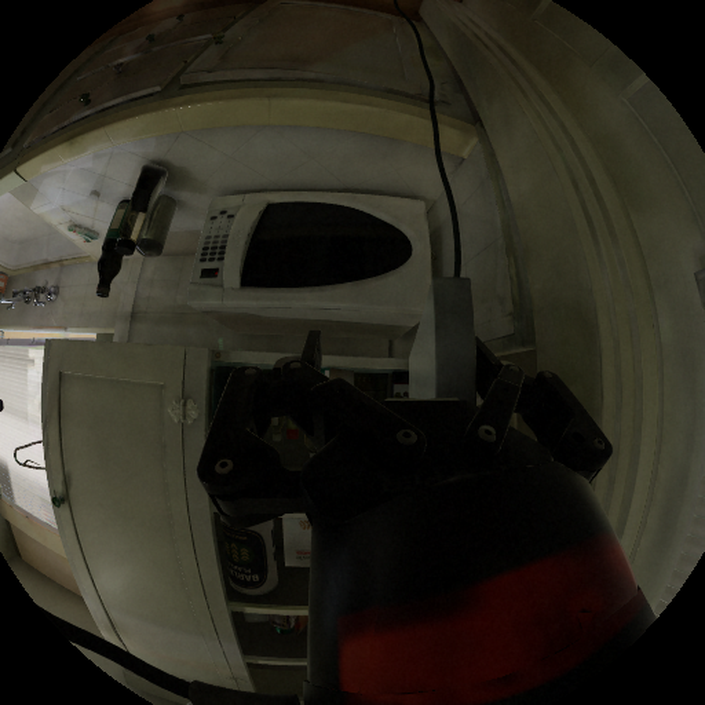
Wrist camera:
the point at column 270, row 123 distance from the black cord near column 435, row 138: 25.5 centimeters
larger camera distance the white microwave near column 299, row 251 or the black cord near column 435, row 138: the white microwave
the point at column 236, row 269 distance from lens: 44.3 centimeters
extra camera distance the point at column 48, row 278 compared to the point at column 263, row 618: 17.5 centimeters
